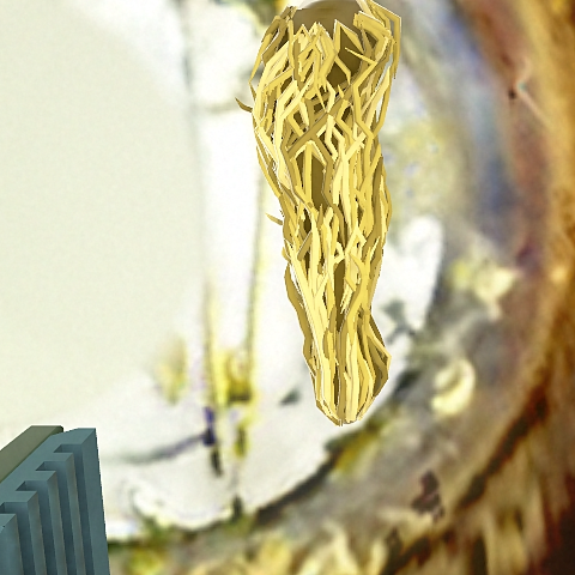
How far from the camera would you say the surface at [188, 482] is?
Roughly 29 centimeters

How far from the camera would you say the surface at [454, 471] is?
Roughly 28 centimeters

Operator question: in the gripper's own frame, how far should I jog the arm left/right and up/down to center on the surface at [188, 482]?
Left 7 centimeters and down 9 centimeters

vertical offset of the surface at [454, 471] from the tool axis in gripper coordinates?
Down 8 centimeters

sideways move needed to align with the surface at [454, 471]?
Right 2 centimeters

